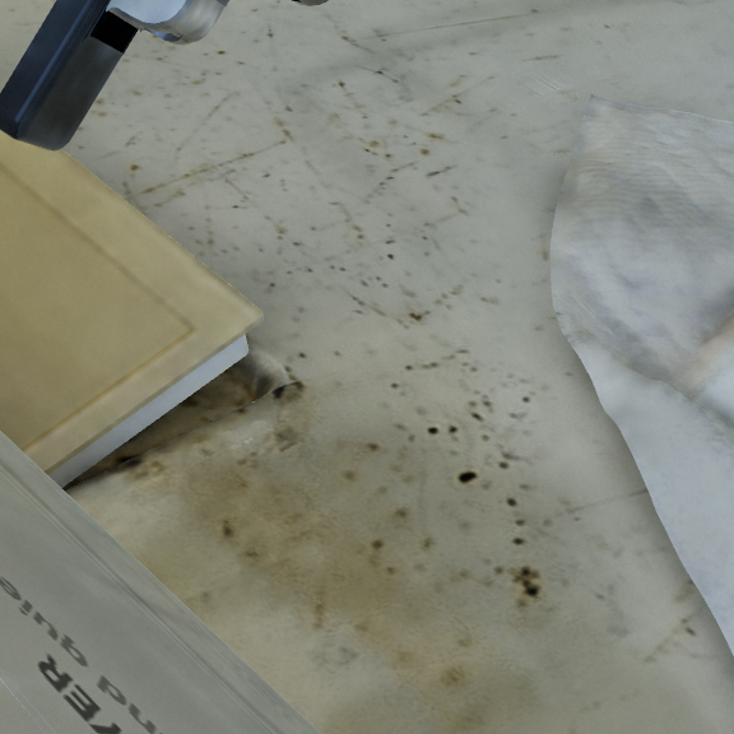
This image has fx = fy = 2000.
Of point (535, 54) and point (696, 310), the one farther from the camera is point (535, 54).
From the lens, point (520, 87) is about 25 inches away.
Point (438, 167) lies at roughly 23 inches from the camera.
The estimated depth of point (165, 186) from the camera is 23 inches.
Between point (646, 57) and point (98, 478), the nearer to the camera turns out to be point (98, 478).
